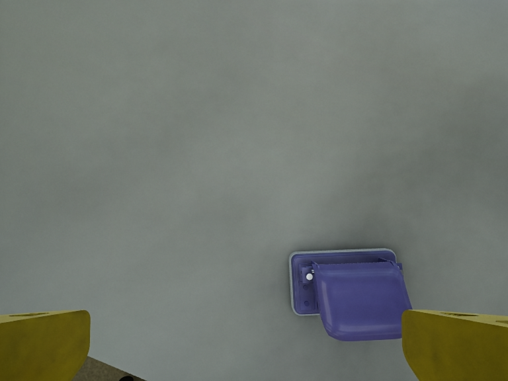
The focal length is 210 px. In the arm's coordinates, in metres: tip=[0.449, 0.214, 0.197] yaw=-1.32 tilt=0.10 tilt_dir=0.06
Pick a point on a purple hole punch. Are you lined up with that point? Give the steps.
Purple hole punch: at (349, 287)
Where the gripper would land: (248, 252)
Offset right in the picture ~ 0.081 m
Offset up in the picture ~ -0.021 m
Picture right, in the arm's axes = (cos(yaw), sin(yaw)) = (cos(-1.32), sin(-1.32)) = (0.248, -0.969)
Picture up, in the arm's axes = (-sin(yaw), cos(yaw)) = (0.969, 0.248)
Move = offset right * picture right + offset up * picture up = 0.081 * (0.248, -0.969) + (-0.021) * (0.969, 0.248) = (0.000, -0.084) m
Goal = tip + move = (0.449, 0.214) + (0.000, -0.084) = (0.449, 0.130) m
Distance to move = sqrt(0.000**2 + (-0.084)**2) = 0.084 m
Lined up (within 0.02 m)? 0.084 >= 0.02, so no
